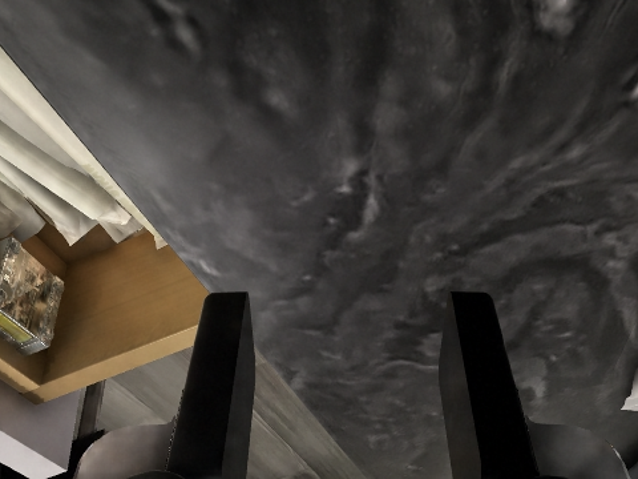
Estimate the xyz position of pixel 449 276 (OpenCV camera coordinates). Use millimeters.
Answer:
(38, 11, 180)

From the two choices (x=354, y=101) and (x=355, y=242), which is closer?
(x=354, y=101)

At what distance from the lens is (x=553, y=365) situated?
0.221 meters

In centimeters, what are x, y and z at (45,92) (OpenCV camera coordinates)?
(-5.5, -2.9, 12.5)

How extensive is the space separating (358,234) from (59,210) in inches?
7.16

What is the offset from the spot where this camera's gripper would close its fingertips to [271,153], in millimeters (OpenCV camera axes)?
(-16, -36, 28)

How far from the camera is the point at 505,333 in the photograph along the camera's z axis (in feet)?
0.667

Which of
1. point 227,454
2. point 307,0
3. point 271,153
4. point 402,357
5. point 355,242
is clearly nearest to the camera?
point 227,454

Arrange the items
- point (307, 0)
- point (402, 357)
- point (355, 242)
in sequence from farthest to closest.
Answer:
point (402, 357), point (355, 242), point (307, 0)

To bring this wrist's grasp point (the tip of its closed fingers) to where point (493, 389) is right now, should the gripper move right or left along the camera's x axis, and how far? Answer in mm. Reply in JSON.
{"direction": "right", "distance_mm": 20}

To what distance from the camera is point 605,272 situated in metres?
0.189

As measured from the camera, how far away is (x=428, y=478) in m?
0.269

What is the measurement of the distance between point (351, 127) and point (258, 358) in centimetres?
151.6

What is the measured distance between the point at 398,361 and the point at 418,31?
0.377 ft

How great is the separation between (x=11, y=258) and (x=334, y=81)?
22.2 centimetres

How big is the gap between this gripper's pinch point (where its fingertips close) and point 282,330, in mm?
75

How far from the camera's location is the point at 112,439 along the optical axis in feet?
0.276

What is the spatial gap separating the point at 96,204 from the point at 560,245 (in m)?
0.202

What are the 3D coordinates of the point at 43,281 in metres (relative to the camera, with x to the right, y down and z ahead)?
(-0.137, 0.021, 0.310)

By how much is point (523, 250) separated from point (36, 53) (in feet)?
0.436

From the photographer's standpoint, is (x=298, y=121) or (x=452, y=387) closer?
(x=452, y=387)

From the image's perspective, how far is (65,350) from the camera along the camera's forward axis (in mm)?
309

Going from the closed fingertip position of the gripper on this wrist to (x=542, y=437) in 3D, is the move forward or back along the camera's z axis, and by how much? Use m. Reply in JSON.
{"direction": "back", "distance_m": 0.031}

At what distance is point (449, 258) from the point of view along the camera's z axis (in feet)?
0.573

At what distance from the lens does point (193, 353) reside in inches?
3.73

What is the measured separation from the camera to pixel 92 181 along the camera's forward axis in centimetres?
28.3

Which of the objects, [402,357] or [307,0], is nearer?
[307,0]
